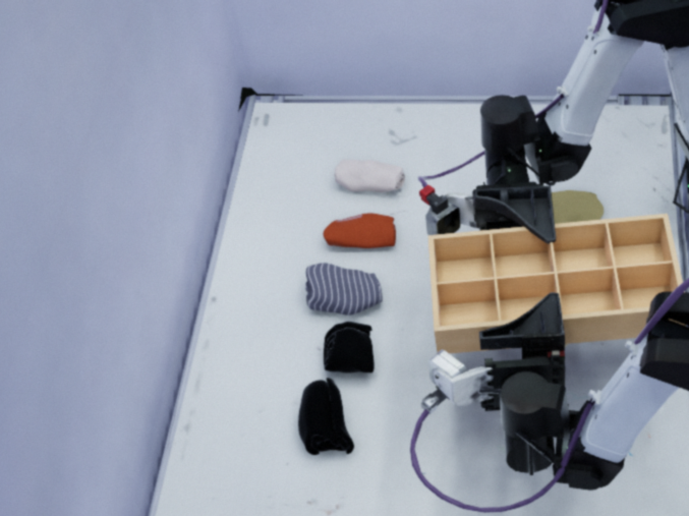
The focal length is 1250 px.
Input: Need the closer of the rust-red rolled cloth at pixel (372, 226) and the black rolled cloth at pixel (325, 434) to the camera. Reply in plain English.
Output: The black rolled cloth is in front.
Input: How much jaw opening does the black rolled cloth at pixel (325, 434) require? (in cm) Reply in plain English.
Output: I'd put it at 6 centimetres.
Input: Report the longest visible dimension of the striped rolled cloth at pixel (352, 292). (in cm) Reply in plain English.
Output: 11 centimetres, roughly.
